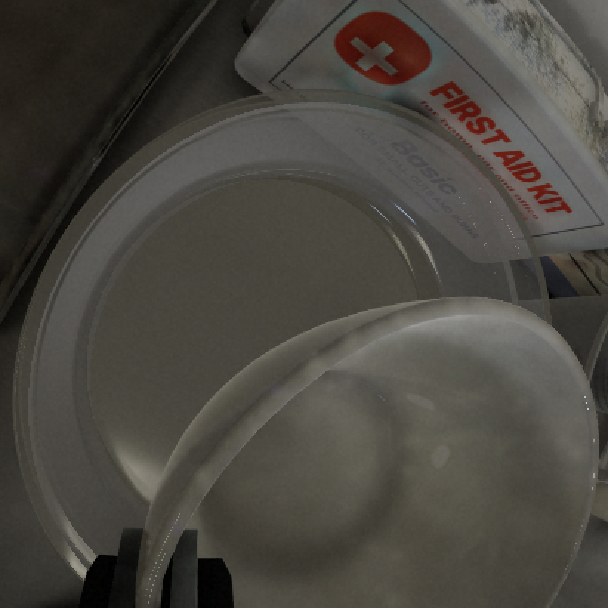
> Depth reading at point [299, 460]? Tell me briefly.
Roughly 0.161 meters.
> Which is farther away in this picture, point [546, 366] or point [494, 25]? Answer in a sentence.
Point [494, 25] sits farther back.
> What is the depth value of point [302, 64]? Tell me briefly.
Looks like 0.214 meters.
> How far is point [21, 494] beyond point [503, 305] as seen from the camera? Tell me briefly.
Roughly 0.124 meters farther from the camera.
